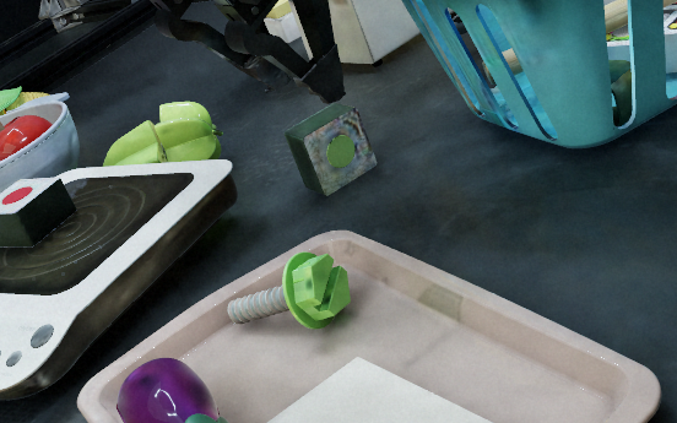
Comparing the spot at pixel (363, 370) with the spot at pixel (353, 82), the nearer to the camera is the spot at pixel (363, 370).
Along the camera's viewing axis, the spot at pixel (540, 261) is 0.434 m out.
distance from the yellow green toy at pixel (177, 129) to the green block at pixel (331, 139) is roughly 0.116 m
The Euclidean distance from the spot at pixel (363, 370) to the spot at pixel (248, 315) measures 0.081 m.
In the real scene, the spot at pixel (90, 66) and the spot at pixel (540, 261) are separated by 0.671 m, point to point.
